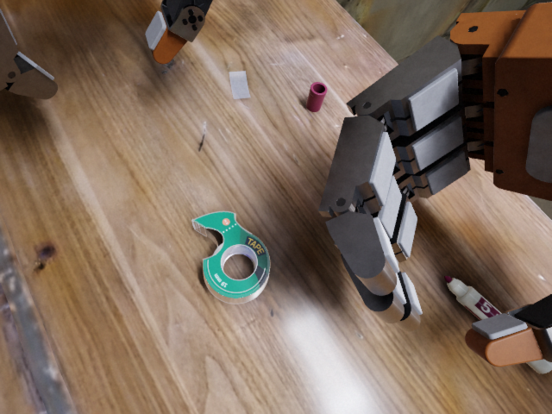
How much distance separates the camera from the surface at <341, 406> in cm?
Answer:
Approx. 24.5 cm
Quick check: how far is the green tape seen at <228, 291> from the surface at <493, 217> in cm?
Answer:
Approx. 28.2 cm
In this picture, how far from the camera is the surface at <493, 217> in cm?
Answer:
Approx. 33.4 cm
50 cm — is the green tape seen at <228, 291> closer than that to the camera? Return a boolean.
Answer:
True
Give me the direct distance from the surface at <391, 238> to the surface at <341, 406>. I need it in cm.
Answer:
Approx. 13.8 cm
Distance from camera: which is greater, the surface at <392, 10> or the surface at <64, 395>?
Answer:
The surface at <392, 10>
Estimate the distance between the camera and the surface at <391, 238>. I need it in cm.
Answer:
Approx. 21.6 cm
